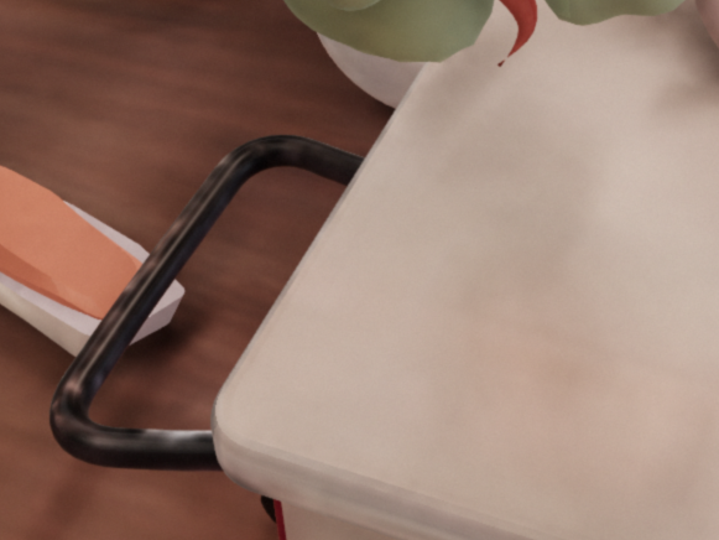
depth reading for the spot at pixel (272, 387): 17.6 cm
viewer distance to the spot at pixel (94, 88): 39.7 cm
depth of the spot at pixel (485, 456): 16.7 cm
